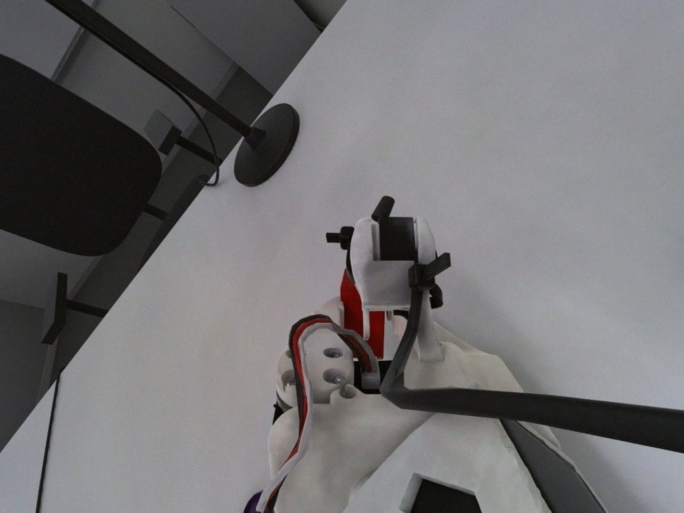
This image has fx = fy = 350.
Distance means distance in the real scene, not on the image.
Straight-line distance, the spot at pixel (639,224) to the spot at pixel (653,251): 14 mm.
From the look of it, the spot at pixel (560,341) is 168 mm from the camera.
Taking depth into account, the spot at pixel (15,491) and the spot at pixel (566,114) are 873 mm apart.
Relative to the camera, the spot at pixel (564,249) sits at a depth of 181 mm.
